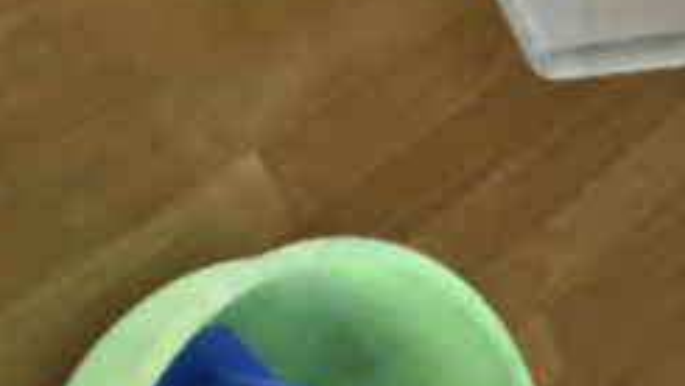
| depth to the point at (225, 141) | 37 centimetres |
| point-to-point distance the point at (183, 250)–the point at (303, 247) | 6 centimetres |
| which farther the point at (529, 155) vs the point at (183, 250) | the point at (529, 155) |
